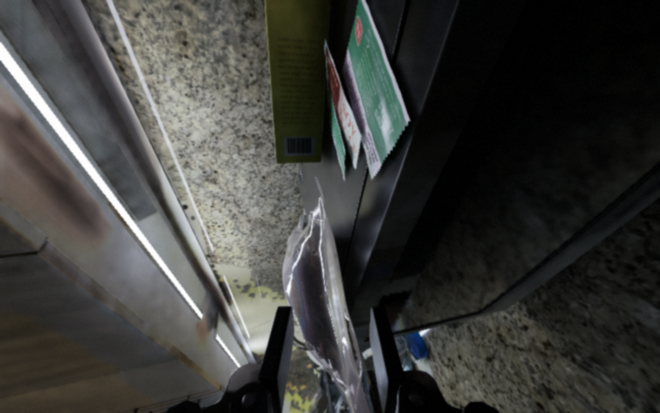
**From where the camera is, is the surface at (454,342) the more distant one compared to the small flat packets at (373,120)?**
yes

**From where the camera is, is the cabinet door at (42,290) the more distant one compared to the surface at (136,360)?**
no

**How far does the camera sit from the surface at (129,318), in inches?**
Close to 13.9 in.

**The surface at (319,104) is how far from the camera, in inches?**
Close to 8.4 in.

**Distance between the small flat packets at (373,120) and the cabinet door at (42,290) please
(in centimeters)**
The distance is about 40.5 cm.

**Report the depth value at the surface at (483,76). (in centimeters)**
I'd say 8.5 cm.

